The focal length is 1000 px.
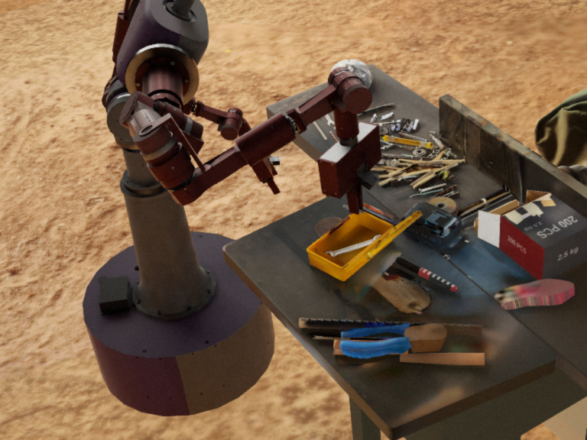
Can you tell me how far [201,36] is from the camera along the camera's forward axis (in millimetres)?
2426

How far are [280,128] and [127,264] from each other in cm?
140.8

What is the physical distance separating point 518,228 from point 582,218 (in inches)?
5.31

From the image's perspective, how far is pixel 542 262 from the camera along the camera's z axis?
79.40 inches

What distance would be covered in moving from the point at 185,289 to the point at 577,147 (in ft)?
3.847

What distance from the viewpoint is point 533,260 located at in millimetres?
2045

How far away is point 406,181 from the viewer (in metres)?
2.351

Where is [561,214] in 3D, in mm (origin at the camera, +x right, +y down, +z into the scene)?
(553, -12, 2070)

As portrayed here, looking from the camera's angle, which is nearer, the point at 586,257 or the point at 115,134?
the point at 586,257

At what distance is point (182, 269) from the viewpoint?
2891 mm

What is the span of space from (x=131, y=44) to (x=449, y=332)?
42.22 inches

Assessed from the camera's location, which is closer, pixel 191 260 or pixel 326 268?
pixel 326 268

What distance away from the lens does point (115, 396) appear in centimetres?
304.9

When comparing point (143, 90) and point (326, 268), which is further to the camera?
point (143, 90)

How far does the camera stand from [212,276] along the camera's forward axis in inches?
120.12

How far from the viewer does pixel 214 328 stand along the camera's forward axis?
9.475 ft

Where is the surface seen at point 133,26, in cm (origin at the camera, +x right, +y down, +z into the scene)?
(-39.6, -48.0, 248.1)

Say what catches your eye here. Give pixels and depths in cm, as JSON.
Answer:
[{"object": "ribbed steel bar", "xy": [313, 321], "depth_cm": 199.5}, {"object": "light brown wooden strip", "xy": [466, 358], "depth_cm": 188.3}, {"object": "yellow plastic box", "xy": [361, 231], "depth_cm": 222.7}, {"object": "dark grey cardboard box", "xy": [549, 226], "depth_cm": 204.3}, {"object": "pink slab", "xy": [516, 298], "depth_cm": 200.0}]
